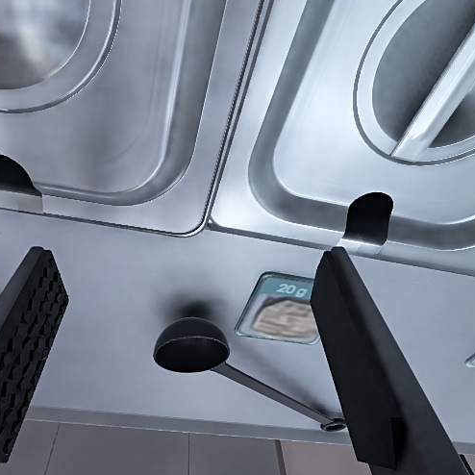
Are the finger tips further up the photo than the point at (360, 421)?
yep

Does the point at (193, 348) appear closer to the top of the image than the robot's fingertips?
nope

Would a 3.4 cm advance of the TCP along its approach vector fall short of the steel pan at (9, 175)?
yep

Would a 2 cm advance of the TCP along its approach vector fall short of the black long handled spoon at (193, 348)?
yep

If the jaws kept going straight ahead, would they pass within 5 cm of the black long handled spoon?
nope

